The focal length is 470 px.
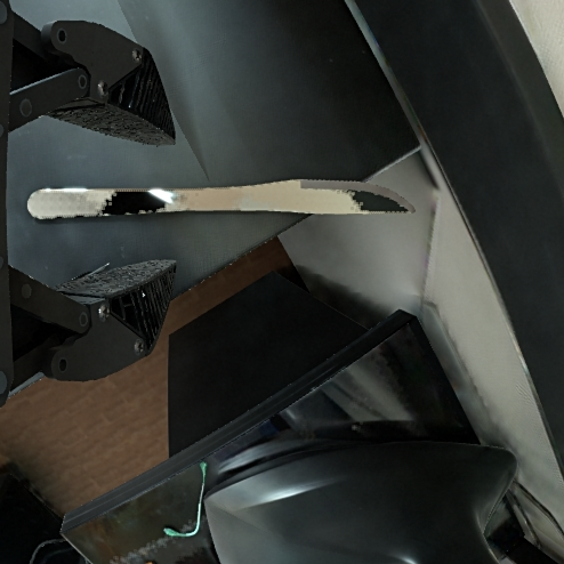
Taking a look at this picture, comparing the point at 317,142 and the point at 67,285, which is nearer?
the point at 67,285

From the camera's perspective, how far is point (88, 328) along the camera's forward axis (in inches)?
5.03

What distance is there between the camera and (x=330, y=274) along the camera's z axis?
2.483ft

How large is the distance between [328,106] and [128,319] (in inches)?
6.15

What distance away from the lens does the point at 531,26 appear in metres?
0.152

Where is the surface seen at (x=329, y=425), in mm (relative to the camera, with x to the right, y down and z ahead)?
(40, 130, 411)

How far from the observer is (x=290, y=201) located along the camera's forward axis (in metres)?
0.240

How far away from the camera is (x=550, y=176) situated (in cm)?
17.2

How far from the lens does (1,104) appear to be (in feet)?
0.234

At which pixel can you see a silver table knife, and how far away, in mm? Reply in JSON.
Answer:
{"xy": [364, 199], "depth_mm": 249}

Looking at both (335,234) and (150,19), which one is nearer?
(150,19)

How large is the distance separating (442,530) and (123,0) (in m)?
0.467

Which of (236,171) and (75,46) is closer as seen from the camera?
(75,46)

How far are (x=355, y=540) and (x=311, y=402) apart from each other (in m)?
0.133

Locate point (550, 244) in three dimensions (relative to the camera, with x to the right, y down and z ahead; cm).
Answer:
(12.8, -1.4, 19.8)

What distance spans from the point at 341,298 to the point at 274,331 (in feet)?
0.525

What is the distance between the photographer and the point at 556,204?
17.9 centimetres

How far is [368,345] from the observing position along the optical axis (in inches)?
16.39
